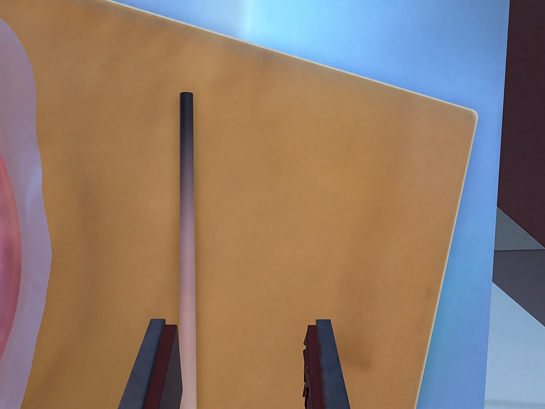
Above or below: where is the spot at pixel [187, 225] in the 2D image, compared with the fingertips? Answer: Above
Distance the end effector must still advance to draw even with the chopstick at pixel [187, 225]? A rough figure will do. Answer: 7 cm
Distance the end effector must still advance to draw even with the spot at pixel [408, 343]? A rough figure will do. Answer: 6 cm
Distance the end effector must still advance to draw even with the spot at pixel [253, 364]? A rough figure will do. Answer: 5 cm
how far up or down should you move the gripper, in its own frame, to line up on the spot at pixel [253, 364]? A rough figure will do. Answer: Down by 5 cm
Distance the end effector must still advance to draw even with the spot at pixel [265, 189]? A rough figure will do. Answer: 9 cm
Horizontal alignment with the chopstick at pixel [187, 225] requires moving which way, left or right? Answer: Left
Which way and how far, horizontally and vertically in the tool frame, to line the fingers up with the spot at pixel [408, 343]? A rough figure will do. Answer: Right by 6 cm, down by 5 cm
